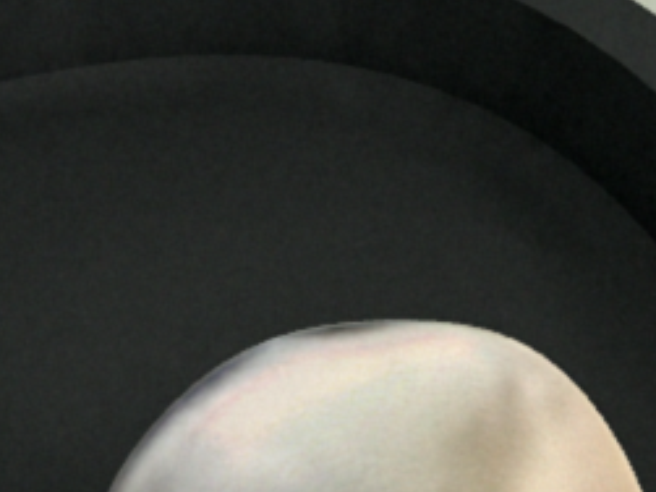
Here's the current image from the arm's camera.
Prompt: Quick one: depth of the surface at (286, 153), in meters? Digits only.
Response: 0.281

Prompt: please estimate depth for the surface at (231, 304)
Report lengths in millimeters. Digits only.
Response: 267

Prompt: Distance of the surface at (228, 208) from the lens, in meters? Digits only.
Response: 0.276

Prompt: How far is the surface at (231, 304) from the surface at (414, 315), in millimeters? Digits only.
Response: 31

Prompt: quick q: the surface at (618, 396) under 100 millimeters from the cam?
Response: no

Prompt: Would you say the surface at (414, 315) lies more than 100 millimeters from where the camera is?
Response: yes

